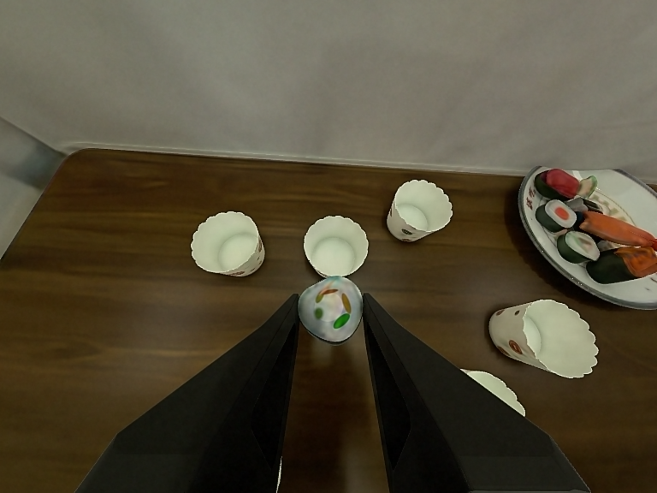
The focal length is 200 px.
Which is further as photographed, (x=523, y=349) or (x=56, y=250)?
(x=56, y=250)

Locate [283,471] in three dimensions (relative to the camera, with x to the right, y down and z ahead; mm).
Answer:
(-37, 186, 164)

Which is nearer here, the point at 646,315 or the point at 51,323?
the point at 51,323

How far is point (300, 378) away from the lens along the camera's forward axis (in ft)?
0.614

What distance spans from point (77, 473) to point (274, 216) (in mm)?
270

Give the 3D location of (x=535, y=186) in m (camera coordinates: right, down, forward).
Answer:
(0.262, -0.077, 0.252)

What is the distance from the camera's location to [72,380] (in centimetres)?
18.0

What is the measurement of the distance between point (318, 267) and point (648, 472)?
0.339 meters

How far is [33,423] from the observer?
169 mm

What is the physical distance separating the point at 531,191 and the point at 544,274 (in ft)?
0.338

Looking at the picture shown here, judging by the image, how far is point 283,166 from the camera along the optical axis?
0.271m

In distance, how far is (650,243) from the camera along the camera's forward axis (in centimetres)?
20.2

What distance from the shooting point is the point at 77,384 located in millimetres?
179

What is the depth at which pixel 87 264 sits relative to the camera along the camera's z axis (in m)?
0.216

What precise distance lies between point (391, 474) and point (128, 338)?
0.250 m

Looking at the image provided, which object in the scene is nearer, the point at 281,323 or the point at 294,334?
the point at 281,323

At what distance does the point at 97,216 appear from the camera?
0.774ft
